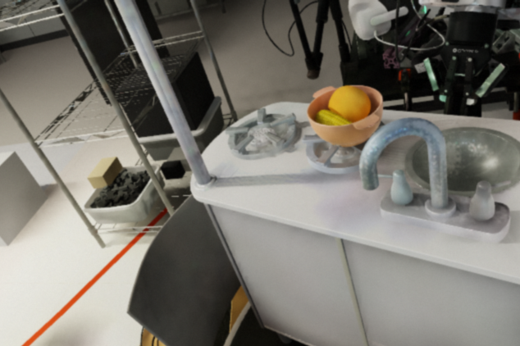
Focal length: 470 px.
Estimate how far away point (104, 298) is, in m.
1.960
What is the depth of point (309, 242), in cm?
70.1
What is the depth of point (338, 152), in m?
0.764
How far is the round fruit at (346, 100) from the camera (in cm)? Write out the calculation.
Actual size ≈ 6.4 cm
Edge pixels: (333, 93), (369, 113)
Apparent size = √((369 − 333)² + (113 − 93)²) = 41 px
Distance = focal length × actual size / apparent size = 470 × 6.4 / 41 = 73.4 cm
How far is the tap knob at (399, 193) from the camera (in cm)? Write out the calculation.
Actual size ≈ 4.5 cm
Edge pixels: (391, 174), (404, 204)
Apparent size = √((404 − 391)² + (204 − 174)²) = 33 px
Distance = focal length × actual size / apparent size = 470 × 4.5 / 33 = 64.1 cm
